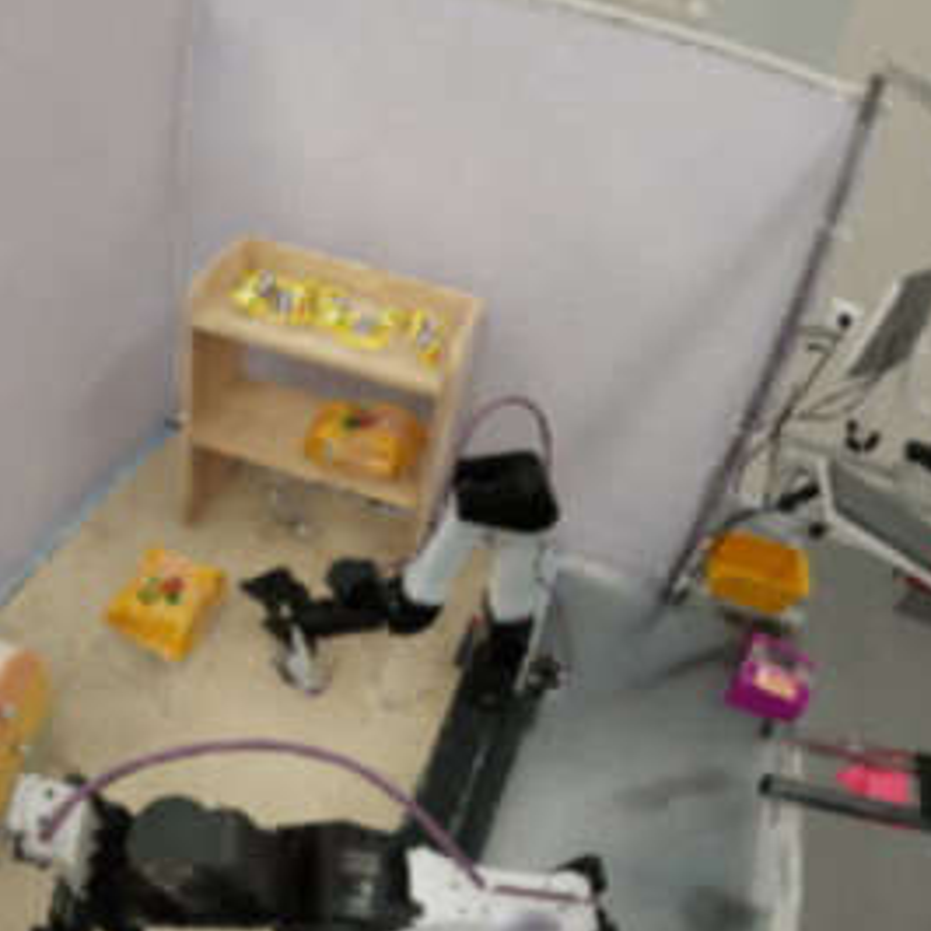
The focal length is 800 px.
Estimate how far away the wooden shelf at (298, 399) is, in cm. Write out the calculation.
Actual size: about 41.0 cm
Edges: (182, 371), (447, 437)
Size in pixels = sqrt((447 - 182)^2 + (437 - 371)^2) = 273 px
Depth = focal length * actual size / size in pixels = 800 * 41.0 / 273 = 120.1 cm
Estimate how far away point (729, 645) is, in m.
1.297
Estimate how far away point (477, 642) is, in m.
1.258
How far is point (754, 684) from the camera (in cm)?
115.8
